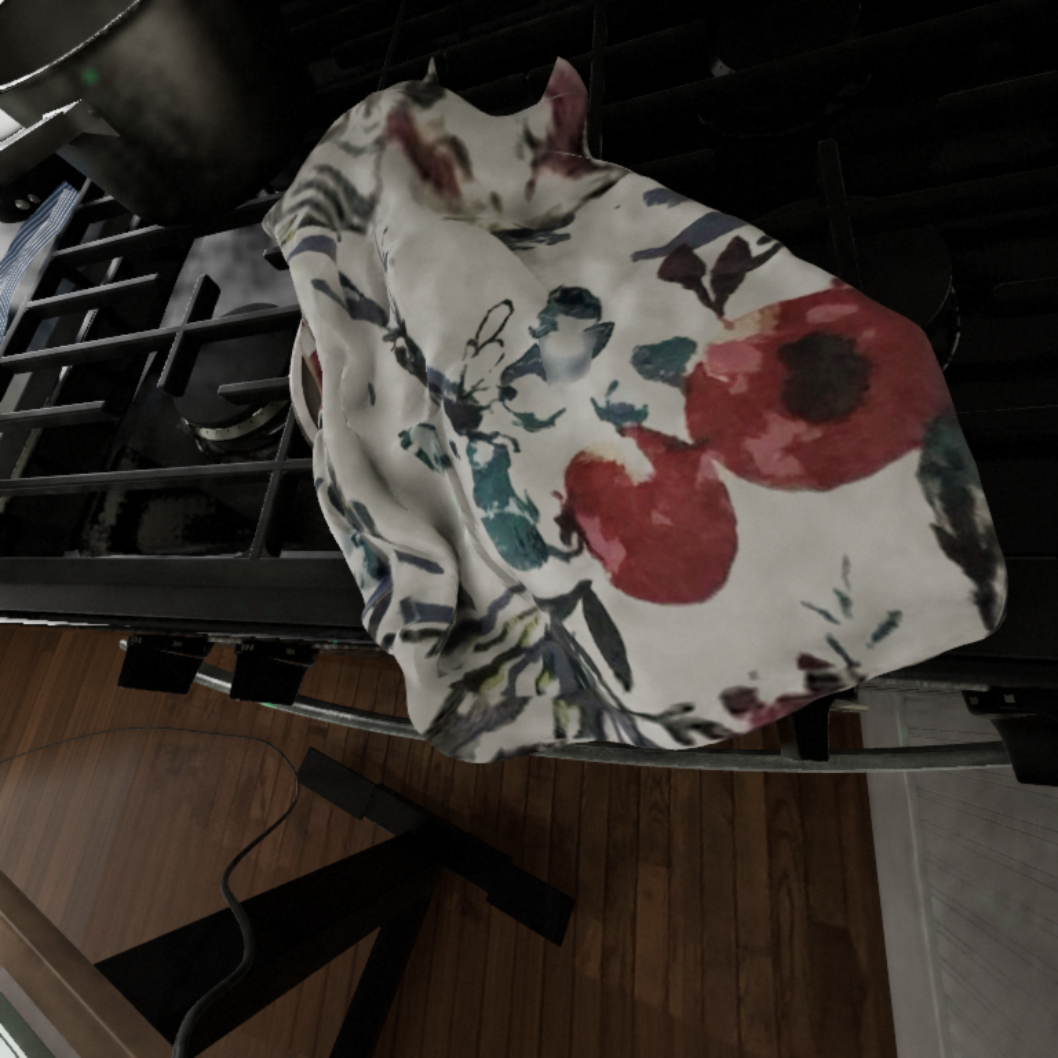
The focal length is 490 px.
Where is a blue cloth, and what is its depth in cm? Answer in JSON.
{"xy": [57, 218], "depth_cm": 38.9}
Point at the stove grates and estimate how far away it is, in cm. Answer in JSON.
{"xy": [791, 75], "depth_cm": 23.9}
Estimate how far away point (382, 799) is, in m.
1.06
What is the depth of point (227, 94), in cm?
28.1
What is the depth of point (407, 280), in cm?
17.2
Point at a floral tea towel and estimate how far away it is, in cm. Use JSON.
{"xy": [626, 427], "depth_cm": 13.2}
